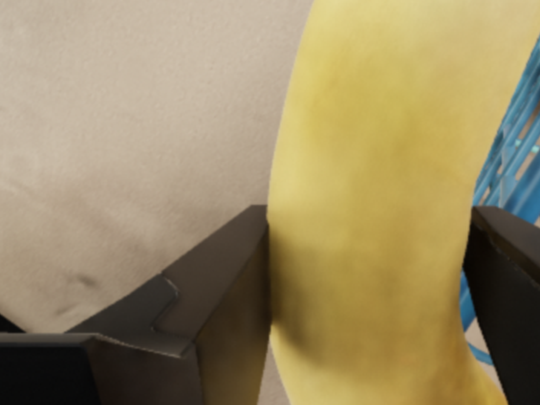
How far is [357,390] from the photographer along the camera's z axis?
9.7 cm

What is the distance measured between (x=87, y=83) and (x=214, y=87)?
7.0 centimetres

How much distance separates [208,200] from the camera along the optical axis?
1.195ft

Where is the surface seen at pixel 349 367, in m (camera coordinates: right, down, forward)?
(0.012, 0.026, 0.095)

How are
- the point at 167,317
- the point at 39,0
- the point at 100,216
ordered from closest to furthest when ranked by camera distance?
the point at 167,317 → the point at 39,0 → the point at 100,216

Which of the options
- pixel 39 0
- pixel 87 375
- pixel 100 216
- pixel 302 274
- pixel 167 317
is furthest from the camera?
pixel 100 216

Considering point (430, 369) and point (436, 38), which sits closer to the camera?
point (436, 38)

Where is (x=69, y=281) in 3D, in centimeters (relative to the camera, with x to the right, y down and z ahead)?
(-13.3, 5.3, 40.9)

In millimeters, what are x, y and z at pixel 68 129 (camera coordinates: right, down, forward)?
(-116, -42, 348)

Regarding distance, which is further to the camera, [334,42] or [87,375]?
[334,42]

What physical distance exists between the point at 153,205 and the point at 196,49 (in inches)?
4.07

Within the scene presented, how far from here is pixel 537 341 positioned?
0.079 metres

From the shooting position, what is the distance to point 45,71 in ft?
1.083

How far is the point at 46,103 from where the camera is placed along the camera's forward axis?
0.340 meters

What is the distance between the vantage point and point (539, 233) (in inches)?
3.57

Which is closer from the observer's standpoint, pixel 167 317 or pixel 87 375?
pixel 87 375

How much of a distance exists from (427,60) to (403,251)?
27mm

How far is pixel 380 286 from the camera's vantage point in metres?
0.087

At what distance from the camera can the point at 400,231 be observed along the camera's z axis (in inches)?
3.29

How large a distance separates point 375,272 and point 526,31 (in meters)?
0.038

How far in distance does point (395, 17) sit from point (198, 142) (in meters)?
0.277

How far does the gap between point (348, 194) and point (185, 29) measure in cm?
25.0

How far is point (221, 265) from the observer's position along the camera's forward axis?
81 mm
